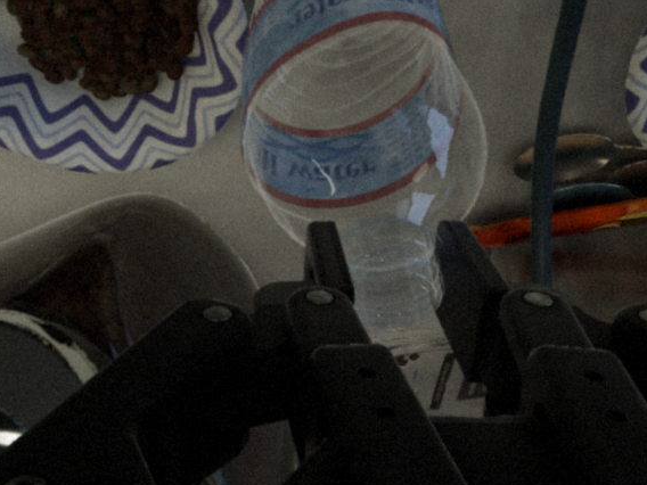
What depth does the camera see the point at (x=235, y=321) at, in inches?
About 4.8 inches
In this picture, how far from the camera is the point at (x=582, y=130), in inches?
About 15.6 inches
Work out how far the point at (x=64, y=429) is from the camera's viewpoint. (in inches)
About 3.7 inches
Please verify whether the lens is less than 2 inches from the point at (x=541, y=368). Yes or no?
No
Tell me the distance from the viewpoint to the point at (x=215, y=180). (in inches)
About 16.0 inches
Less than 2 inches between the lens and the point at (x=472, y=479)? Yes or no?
No
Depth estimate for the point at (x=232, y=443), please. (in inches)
About 5.0 inches
